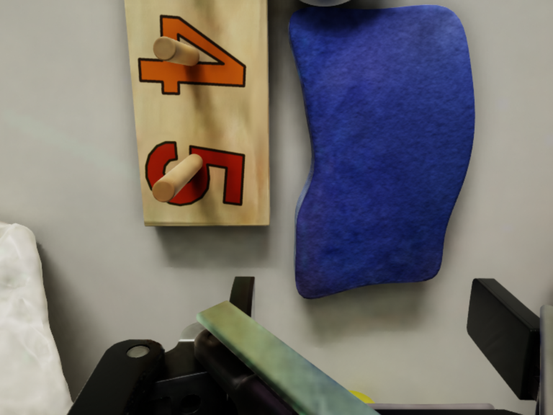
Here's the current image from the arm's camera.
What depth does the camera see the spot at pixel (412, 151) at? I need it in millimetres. 177 mm
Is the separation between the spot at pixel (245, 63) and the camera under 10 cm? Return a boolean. False
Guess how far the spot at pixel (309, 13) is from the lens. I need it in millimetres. 163 mm
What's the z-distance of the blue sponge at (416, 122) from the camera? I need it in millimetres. 174 mm
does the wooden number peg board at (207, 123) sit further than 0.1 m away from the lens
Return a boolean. True
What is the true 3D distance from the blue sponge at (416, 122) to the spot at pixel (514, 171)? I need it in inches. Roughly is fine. 2 in
